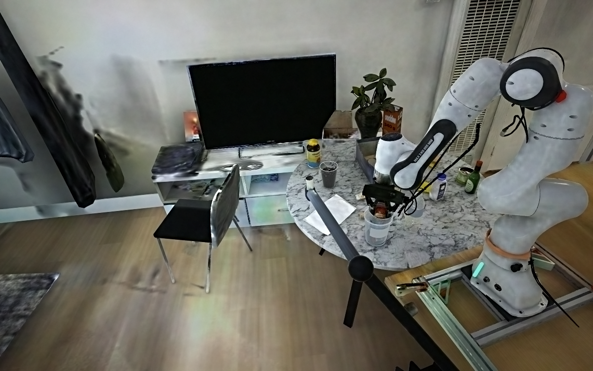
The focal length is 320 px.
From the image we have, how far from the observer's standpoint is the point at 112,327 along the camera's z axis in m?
1.918

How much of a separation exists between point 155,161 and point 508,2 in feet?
8.305

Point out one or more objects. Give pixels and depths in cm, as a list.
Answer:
- chair (200,229): 187.8 cm
- television (300,84): 208.0 cm
- potted plant (372,116): 208.2 cm

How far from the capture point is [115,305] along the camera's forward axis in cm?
204.2

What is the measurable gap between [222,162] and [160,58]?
0.803m

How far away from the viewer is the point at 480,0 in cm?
196.2

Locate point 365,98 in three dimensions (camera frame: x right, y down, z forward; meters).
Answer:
(0.452, -0.567, 2.062)

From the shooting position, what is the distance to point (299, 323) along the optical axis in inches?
73.47

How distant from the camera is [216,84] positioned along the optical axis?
2.048 m

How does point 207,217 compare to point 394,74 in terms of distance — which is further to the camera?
point 394,74

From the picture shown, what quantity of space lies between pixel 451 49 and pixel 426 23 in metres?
0.246

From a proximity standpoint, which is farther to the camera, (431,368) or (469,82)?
(431,368)

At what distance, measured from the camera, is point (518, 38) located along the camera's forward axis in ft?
7.432

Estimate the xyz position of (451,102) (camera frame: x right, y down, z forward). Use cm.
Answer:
(42.1, -22.4, 85.7)

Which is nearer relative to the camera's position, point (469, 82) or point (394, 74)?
point (469, 82)

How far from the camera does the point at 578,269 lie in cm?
204.5

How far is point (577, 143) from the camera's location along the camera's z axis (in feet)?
2.416

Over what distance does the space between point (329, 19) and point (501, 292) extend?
1.847 meters
